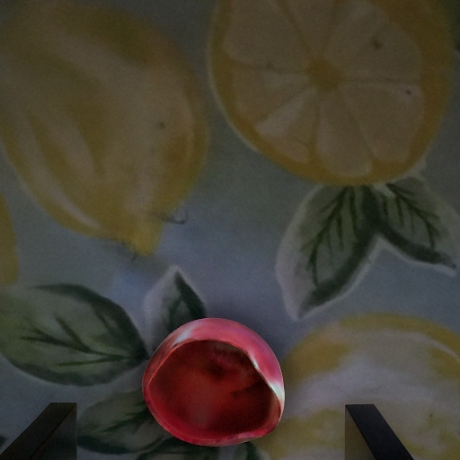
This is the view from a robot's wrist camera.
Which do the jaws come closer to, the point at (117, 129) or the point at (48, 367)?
The point at (48, 367) is closer.
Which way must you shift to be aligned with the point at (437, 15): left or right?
I'd say right.
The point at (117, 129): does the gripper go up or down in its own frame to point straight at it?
Shift up.
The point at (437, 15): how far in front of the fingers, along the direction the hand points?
Around 33 mm to go.
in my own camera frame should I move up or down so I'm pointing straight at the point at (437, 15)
Shift up.
